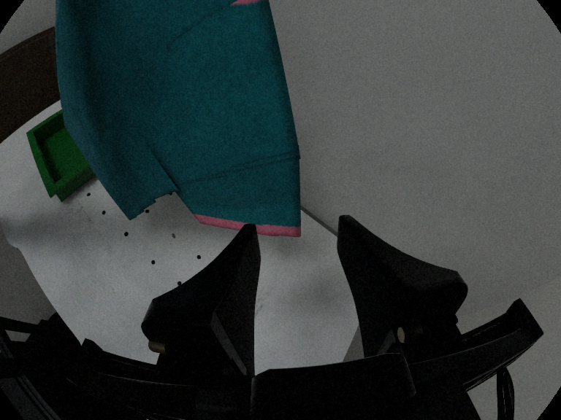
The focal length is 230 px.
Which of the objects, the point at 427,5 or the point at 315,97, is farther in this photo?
the point at 315,97

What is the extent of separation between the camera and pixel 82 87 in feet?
0.460

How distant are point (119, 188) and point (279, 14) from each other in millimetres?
389

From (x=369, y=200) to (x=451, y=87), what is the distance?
0.965 feet

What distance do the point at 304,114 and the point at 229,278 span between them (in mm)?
421

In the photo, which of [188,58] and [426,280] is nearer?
[426,280]

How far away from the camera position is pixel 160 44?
8.5cm

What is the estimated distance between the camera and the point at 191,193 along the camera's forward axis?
0.171 meters

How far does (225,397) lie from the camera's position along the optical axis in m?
0.028

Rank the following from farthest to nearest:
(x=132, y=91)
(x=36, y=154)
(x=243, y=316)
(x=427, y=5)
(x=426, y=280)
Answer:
(x=36, y=154)
(x=427, y=5)
(x=132, y=91)
(x=243, y=316)
(x=426, y=280)

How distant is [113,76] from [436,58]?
39.5 cm

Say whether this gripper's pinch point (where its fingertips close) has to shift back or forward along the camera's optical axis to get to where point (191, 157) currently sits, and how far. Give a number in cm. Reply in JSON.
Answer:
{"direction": "forward", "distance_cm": 2.1}

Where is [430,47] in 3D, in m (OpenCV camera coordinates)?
(0.223, -0.242, 0.227)

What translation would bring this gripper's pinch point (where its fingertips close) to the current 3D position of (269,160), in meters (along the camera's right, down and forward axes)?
(-0.015, -0.039, 0.004)

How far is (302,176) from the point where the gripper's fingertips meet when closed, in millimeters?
433

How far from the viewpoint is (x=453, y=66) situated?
0.735 ft

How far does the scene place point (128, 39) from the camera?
0.281ft

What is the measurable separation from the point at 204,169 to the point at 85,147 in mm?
275

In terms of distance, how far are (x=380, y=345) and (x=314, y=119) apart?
1.398 feet

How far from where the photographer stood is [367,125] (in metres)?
0.374

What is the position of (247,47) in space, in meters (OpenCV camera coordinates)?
(-0.014, -0.070, 0.080)

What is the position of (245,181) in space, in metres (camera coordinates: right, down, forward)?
(-0.021, -0.017, 0.140)

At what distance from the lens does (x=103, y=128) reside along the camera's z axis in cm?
16.8

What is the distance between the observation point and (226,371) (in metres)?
0.052

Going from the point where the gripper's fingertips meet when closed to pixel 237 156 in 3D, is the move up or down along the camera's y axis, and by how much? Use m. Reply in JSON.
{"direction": "up", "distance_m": 0.042}

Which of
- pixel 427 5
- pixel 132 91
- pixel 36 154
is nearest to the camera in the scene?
pixel 132 91

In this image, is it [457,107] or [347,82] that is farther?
[347,82]
